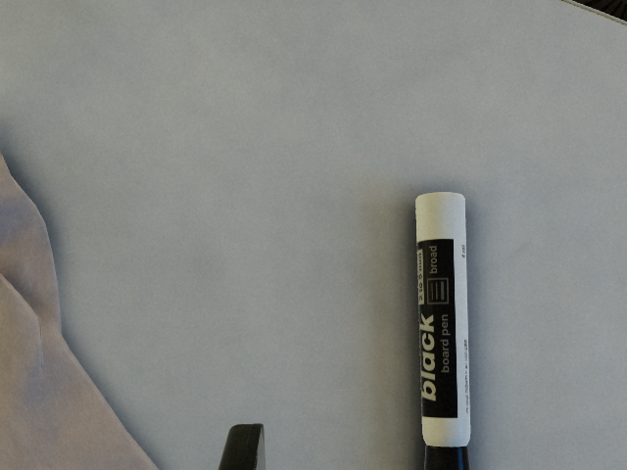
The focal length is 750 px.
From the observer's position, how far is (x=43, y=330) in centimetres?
27.9

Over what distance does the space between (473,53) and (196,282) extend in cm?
14.5

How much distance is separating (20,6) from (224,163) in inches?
4.22

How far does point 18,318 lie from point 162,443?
70mm

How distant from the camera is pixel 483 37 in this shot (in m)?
0.31

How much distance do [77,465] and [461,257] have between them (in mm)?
158

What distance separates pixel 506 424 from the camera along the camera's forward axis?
11.07 inches

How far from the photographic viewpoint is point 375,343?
11.24 inches

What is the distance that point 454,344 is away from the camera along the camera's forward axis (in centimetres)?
26.8

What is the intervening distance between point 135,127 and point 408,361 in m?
0.14

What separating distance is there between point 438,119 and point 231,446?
194 mm

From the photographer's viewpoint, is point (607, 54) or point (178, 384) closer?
point (178, 384)

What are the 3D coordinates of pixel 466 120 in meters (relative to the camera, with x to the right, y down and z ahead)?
(0.061, -0.046, 0.300)

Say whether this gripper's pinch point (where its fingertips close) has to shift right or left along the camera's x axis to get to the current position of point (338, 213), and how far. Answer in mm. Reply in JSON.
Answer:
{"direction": "left", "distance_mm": 23}

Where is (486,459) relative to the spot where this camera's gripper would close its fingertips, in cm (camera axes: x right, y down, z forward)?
(3.2, 3.9, 11.3)

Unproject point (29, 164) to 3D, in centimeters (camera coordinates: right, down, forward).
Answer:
(-11.2, -2.8, 29.5)

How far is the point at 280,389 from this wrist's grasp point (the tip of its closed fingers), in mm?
126

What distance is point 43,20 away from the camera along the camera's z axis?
0.30 m

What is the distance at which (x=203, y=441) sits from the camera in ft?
0.91

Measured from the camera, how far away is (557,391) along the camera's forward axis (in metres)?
0.28

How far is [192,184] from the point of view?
295 millimetres

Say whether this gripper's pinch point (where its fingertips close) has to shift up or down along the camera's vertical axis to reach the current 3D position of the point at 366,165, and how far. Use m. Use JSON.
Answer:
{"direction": "up", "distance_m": 0.071}

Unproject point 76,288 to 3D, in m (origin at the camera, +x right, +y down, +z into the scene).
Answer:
(-0.091, 0.020, 0.287)

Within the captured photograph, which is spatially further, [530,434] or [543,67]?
[543,67]

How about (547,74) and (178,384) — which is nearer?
(178,384)
